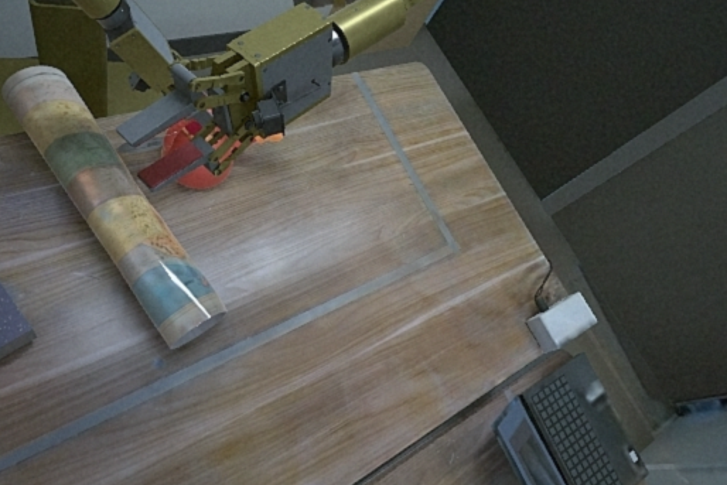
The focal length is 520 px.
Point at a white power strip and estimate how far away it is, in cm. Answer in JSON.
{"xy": [560, 331], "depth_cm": 103.6}
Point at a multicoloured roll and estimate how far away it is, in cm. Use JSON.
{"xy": [86, 150], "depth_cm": 77.6}
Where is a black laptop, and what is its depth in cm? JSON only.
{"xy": [560, 451], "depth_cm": 101.4}
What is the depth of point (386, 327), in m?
0.948
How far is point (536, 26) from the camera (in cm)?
225.5
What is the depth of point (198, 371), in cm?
79.6
